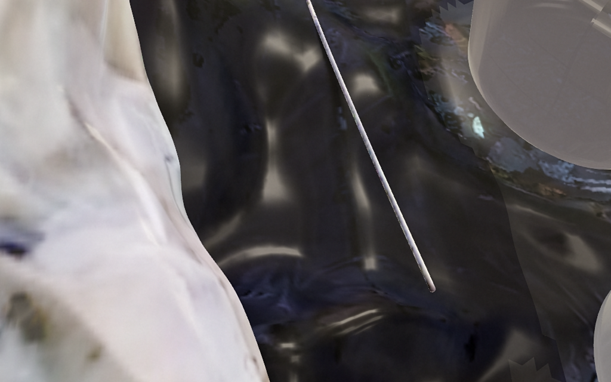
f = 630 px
For my depth test, please say which of the spot at (242, 70) and the spot at (19, 139) is the farther object.
=> the spot at (242, 70)
What is the Euclidean distance between the spot at (242, 70) and the thin wire stake near (372, 152)?
=> about 7.0 cm
is the thin wire stake near (372, 152) further away than 50 cm from cam
True or false?
=> false
How much is the distance from the spot at (69, 246) to the spot at (440, 74)?
=> about 21.7 cm
Give me the range from the camera to the spot at (440, 74).
=> about 31.1 cm
Please determine how far apart the spot at (6, 206) and the spot at (59, 71) are.
=> about 3.6 cm
Next, the distance between the spot at (165, 145) and the spot at (19, 139).
=> about 4.0 cm
Looking at this photo, would you say the spot at (165, 145) is nearer to the camera than the spot at (59, 71)? True or false?
=> false
